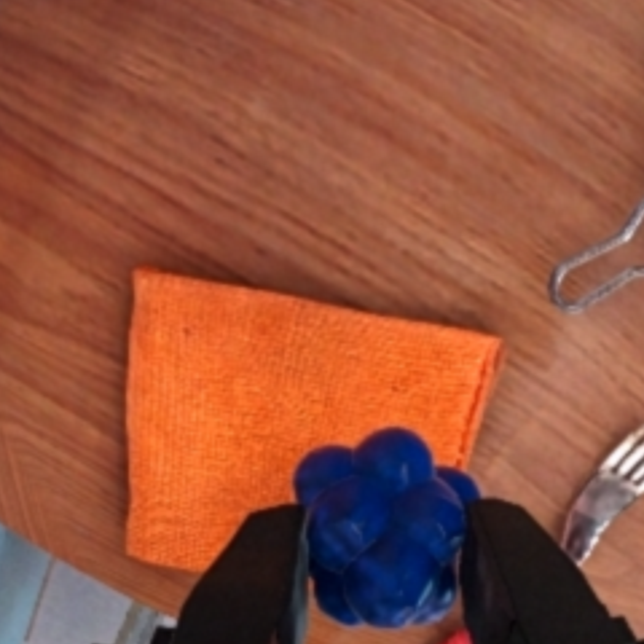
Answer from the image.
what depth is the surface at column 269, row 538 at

98mm

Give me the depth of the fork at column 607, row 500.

172mm

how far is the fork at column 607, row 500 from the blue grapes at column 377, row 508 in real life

116mm

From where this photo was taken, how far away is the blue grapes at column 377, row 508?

103mm

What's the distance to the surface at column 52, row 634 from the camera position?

1095mm

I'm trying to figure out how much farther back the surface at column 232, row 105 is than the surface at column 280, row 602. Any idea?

66mm

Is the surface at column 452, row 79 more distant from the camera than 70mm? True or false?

true

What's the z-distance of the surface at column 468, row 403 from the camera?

159mm

